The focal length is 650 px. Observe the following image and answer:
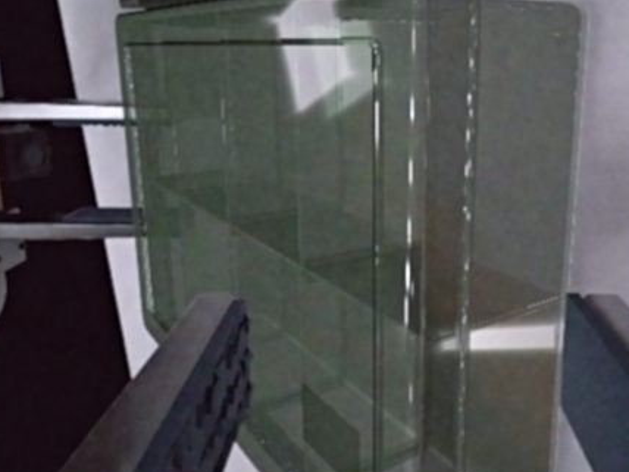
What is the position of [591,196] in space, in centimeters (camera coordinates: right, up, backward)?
(6.0, 0.9, -13.5)

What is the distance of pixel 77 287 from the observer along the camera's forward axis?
1.38 metres

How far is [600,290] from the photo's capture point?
0.14 meters

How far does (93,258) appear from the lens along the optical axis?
1400mm

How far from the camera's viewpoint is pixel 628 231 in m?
0.13

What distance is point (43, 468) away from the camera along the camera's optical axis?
4.139 ft

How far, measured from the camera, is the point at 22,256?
0.34 m

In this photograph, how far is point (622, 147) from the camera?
0.13 m

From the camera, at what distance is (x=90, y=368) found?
4.406ft

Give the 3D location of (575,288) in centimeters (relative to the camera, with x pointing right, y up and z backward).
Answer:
(5.9, -1.2, -14.3)

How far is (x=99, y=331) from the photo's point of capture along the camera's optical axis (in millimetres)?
1348
